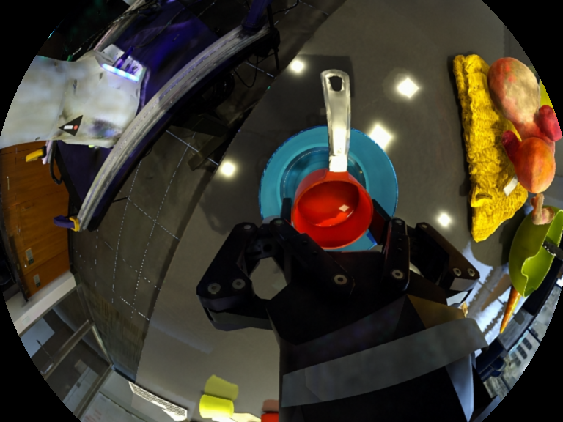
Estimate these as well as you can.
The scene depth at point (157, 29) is 203 millimetres.
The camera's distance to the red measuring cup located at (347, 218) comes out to 180 millimetres.
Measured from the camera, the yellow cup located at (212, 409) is 320 millimetres away.
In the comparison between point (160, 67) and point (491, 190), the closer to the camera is point (491, 190).
